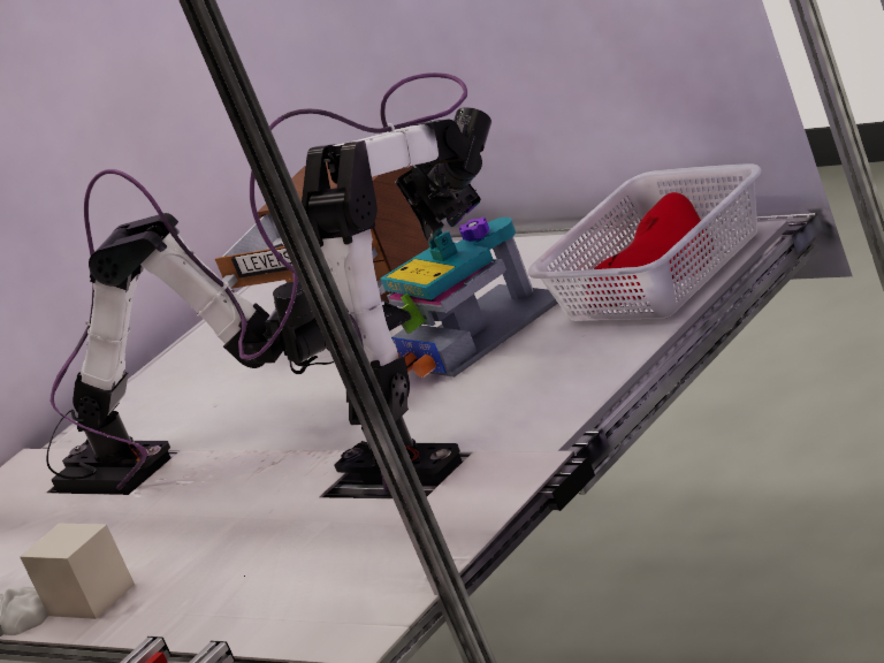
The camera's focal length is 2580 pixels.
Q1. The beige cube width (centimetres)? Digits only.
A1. 13

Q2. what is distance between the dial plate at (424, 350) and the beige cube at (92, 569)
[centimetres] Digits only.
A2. 66

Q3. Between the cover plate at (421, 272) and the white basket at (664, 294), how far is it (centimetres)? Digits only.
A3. 41

